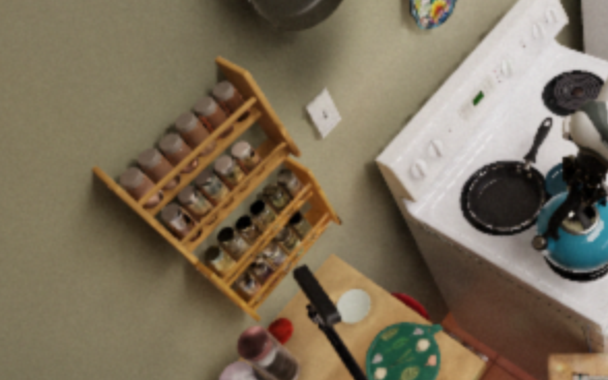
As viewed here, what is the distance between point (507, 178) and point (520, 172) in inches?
1.59

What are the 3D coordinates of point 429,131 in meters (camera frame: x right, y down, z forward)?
(0.332, -0.155, 1.598)

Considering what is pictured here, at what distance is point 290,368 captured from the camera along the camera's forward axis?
5.169 feet

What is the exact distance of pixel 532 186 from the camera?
5.337ft

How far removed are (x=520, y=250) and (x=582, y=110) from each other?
1.949ft

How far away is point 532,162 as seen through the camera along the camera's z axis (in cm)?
162.9

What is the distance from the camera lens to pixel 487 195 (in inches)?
65.88

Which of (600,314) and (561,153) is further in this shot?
(561,153)

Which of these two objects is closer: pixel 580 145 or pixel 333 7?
pixel 580 145

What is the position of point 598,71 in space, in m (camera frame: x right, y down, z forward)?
(0.899, -0.361, 1.770)

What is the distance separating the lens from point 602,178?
122.4 cm

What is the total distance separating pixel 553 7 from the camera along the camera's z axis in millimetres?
1717

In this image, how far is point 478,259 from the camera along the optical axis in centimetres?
162.5

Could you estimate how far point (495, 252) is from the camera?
1.583m

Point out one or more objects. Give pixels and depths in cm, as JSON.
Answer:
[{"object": "black frying pan", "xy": [524, 193], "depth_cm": 162.9}, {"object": "blue kettle", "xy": [565, 252], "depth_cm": 135.8}, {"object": "green pot holder", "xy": [412, 350], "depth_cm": 152.4}, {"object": "jar", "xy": [242, 378], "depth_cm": 152.8}]

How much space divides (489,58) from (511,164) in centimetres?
30.7

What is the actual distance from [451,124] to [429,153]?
0.108 meters

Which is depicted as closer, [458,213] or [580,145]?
[580,145]
